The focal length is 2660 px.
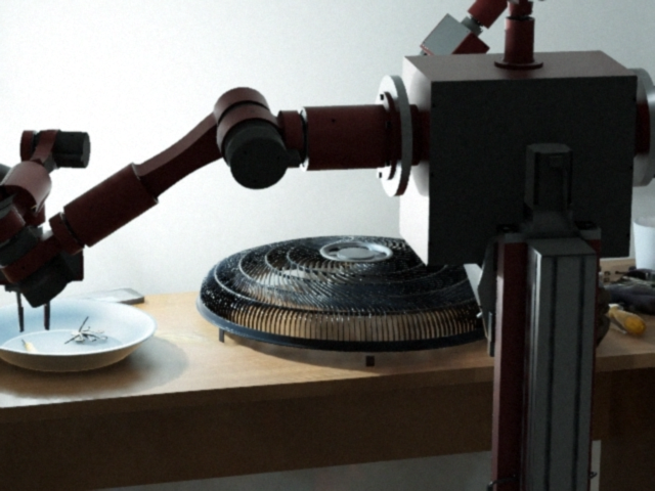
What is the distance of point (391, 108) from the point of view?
3.804 meters

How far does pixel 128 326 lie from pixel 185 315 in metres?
0.165

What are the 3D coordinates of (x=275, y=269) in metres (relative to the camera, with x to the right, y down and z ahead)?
(-0.086, 0.040, 4.452)

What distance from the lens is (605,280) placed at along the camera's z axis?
15.506 feet

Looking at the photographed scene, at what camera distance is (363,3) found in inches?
185.10

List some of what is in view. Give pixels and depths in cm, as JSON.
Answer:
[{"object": "black fan", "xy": [372, 274], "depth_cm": 441.1}]

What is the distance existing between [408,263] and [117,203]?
765 mm

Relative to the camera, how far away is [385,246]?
15.011 ft

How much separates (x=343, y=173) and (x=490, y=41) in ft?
1.166

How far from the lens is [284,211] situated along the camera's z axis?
476.6 centimetres

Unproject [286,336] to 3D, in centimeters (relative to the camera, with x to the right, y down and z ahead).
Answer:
(-6.7, 14.7, 431.0)

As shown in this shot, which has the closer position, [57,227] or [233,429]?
[57,227]

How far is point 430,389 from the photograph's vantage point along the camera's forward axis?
15.767 feet

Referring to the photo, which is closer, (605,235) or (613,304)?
(605,235)

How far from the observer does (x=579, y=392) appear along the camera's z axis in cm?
371.2

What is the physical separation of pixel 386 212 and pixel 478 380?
0.601 metres

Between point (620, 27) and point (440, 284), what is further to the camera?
point (620, 27)

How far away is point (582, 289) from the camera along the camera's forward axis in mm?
3681
